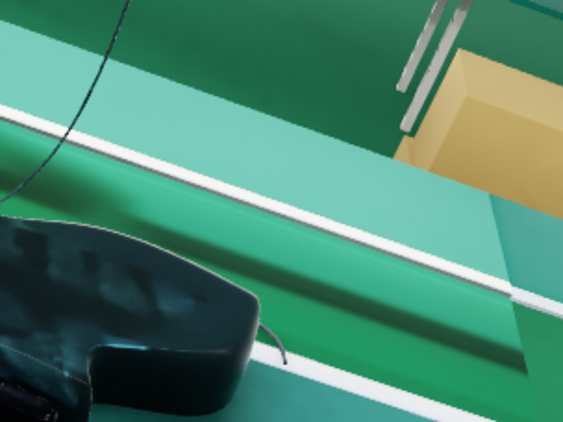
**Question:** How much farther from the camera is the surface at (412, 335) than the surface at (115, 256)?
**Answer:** 0.33 m

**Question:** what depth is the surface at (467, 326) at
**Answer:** 1.81 m

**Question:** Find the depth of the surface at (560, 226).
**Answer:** 2.28 m

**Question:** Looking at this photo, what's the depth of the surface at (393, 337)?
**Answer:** 1.70 m

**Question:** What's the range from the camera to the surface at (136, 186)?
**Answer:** 1.81 m

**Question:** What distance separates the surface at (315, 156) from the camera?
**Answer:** 2.14 m

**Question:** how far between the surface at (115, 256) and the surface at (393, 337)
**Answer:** 0.53 m

